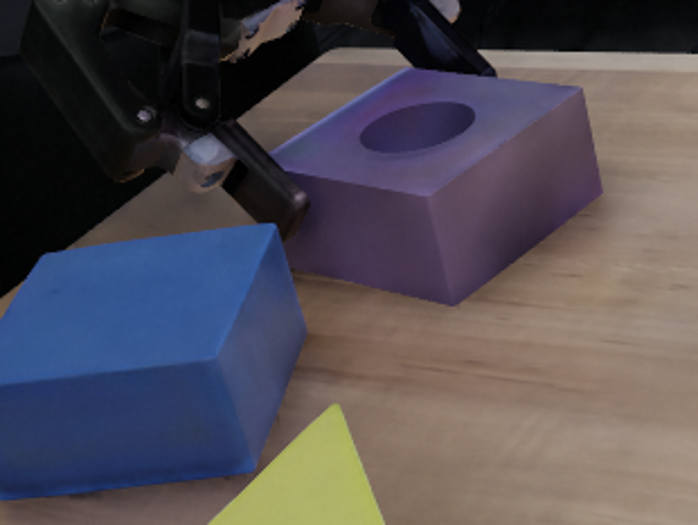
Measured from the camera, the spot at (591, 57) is 27.9 in away.
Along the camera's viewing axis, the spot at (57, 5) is 23.2 in out.
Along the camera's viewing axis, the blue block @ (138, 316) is 20.6 in out.
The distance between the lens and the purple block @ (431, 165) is 22.3 in.
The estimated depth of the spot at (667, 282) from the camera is 21.4 in.
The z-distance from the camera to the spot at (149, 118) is 22.8 in.
